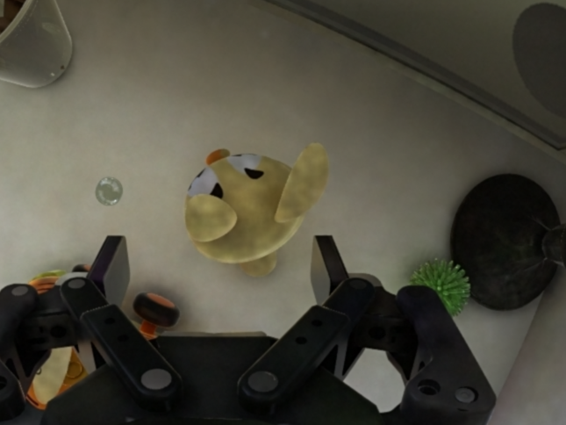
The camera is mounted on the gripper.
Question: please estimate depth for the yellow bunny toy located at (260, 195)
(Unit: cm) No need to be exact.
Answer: 20cm

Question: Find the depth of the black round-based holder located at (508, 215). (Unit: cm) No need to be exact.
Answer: 29cm

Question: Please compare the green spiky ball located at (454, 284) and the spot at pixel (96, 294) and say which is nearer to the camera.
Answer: the spot at pixel (96, 294)

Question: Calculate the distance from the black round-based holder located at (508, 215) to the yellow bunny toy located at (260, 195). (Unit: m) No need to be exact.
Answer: 0.19m

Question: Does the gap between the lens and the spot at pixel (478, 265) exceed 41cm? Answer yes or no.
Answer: no

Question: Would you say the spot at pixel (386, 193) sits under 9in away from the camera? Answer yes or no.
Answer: no

